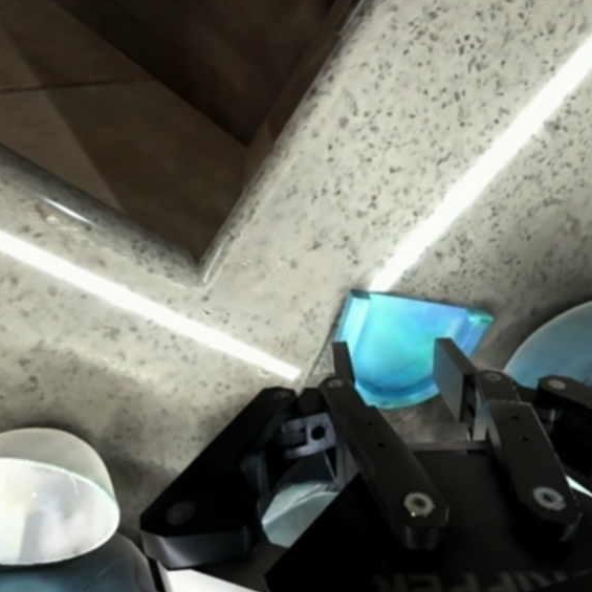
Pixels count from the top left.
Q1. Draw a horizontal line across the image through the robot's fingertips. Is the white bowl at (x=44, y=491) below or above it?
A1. below

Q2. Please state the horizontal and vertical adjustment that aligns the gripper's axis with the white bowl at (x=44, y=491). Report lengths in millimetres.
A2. left by 262 mm, down by 161 mm

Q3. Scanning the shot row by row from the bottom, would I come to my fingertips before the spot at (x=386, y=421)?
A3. no

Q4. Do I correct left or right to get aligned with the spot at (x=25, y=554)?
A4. left

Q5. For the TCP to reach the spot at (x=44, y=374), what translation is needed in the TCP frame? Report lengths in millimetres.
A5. left by 229 mm, down by 49 mm, forward by 83 mm

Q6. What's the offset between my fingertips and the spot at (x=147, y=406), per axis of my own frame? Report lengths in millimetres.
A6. left by 171 mm, down by 88 mm, forward by 100 mm

